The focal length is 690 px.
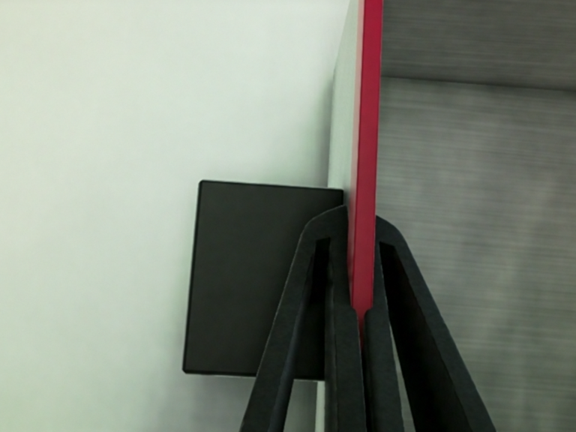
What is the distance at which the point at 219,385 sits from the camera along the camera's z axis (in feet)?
0.552

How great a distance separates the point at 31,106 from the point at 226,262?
8.4 cm

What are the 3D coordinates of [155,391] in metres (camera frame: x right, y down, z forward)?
(-0.032, 0.042, 0.168)

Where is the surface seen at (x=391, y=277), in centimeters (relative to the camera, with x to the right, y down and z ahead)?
(1.7, 1.0, 11.5)

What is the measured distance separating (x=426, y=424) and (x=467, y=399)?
15 mm

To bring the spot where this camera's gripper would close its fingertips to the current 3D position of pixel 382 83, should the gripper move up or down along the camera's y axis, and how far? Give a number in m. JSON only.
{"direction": "up", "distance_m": 0.038}

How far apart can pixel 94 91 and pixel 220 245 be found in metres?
0.075

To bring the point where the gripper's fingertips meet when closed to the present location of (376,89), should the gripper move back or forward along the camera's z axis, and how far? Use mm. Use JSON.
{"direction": "back", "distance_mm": 19}

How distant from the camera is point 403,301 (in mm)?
107

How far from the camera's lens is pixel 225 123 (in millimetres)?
180

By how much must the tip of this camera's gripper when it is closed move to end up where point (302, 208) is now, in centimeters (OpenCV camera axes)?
(-0.8, -0.5, 0.7)

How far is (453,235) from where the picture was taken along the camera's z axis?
17.1 cm

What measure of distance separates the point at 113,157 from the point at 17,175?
0.024 meters

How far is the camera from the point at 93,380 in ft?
0.550

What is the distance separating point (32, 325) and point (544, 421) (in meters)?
0.125

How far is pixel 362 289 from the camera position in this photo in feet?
0.322

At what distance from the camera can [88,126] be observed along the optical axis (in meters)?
0.179

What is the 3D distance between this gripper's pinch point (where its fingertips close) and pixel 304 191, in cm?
1.4

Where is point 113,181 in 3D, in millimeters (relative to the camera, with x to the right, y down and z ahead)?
(-44, -9, 176)

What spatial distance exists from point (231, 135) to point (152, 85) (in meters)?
0.024

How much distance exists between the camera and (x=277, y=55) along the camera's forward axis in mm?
184

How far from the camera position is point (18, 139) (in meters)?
0.178
